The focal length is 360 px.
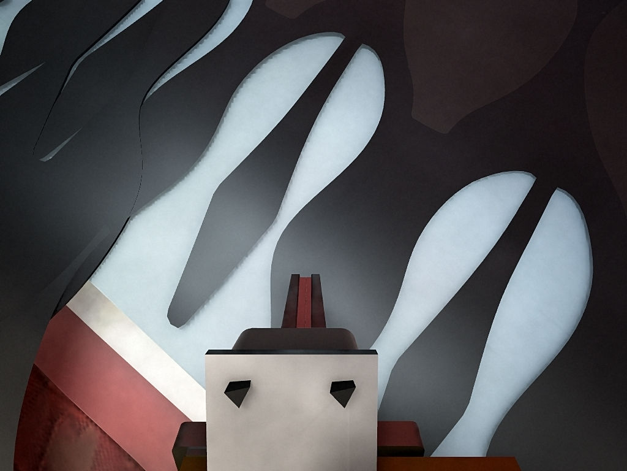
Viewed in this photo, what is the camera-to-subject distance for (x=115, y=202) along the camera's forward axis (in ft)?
0.667

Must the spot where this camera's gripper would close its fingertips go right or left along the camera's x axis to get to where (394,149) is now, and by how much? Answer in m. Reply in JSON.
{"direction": "right", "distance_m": 0.052}

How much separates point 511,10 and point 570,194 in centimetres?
14.1

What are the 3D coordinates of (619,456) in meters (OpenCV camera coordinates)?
(0.141, 0.101, 0.165)

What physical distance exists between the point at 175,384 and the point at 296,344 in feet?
0.587

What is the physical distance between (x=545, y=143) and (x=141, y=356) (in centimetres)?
27.6

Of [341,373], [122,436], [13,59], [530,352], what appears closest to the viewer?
[341,373]

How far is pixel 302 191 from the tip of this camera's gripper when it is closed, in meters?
0.073

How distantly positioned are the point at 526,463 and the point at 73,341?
0.252 metres

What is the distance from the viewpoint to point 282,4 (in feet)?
0.823

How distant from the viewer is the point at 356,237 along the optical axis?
7.77 inches

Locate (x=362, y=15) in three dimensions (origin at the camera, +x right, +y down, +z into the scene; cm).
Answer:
(3.4, -15.1, 24.7)

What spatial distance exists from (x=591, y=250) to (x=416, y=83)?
5.53 inches

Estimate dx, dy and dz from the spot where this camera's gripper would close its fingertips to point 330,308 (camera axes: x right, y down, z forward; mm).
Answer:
(12, 11, 27)

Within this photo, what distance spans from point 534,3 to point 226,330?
30.0cm

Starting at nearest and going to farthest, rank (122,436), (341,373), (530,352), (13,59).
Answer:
(341,373)
(530,352)
(122,436)
(13,59)

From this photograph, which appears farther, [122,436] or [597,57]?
[597,57]

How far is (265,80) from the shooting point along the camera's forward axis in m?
0.234

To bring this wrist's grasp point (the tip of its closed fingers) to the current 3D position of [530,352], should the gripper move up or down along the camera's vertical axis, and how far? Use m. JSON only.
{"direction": "down", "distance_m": 0.033}

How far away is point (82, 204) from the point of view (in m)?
0.203

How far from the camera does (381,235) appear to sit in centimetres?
19.8

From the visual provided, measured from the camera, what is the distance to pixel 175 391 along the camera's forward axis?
0.686 feet

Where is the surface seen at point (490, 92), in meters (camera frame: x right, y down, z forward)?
(0.113, -0.091, 0.229)

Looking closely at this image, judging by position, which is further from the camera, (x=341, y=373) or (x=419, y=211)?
(x=419, y=211)

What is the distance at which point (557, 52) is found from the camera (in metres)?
0.239

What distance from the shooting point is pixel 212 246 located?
0.195m

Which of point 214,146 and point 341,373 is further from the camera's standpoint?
point 214,146
